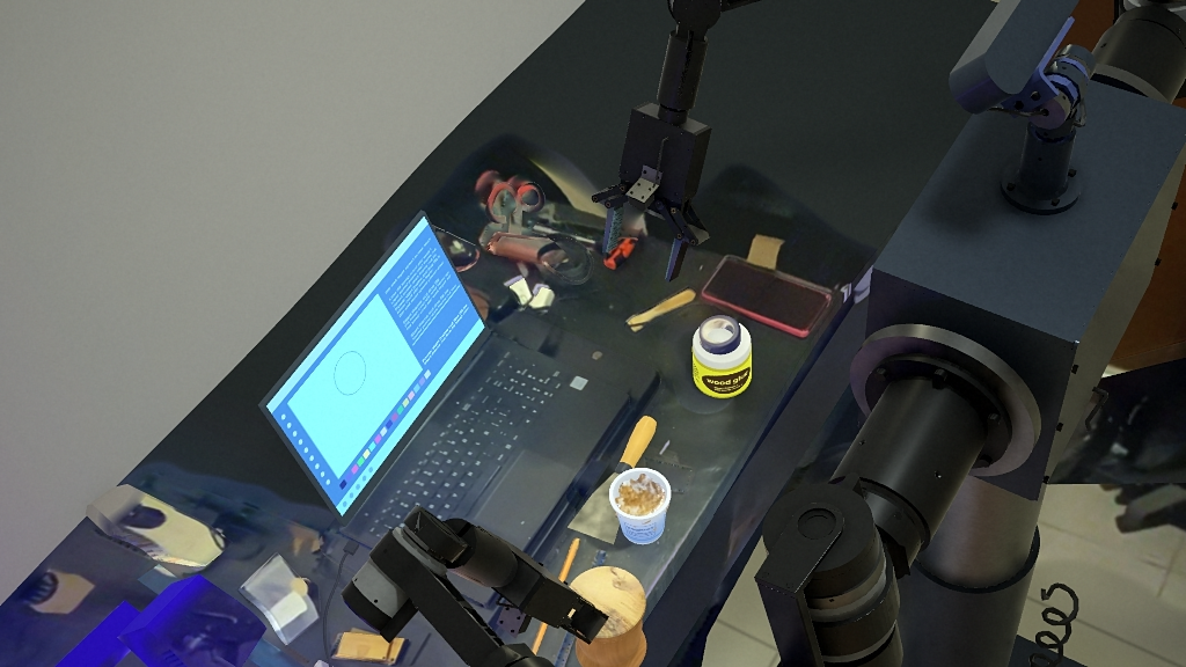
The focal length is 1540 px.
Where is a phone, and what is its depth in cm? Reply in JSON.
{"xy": [771, 295], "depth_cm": 214.1}
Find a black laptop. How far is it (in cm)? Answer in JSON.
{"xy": [445, 448], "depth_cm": 200.1}
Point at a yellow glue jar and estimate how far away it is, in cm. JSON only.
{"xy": [727, 378], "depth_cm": 201.0}
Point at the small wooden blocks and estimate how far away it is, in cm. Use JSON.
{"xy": [365, 652], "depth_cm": 183.5}
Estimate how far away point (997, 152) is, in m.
1.370
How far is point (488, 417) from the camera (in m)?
2.026
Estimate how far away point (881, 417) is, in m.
1.264
